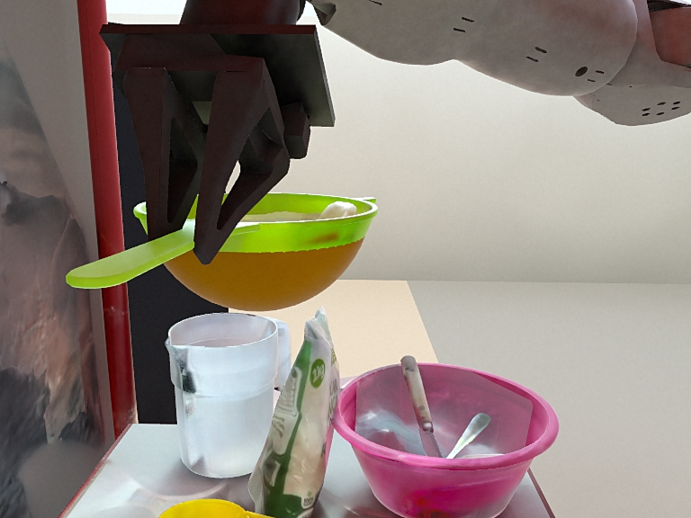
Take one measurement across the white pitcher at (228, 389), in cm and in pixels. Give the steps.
Physical span ≈ 19.5 cm
Endpoints: (228, 312), (228, 477)
Span in pixels = 477 - 312 = 165 px
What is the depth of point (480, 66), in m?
0.49
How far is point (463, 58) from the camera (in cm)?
47.3
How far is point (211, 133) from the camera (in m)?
0.27
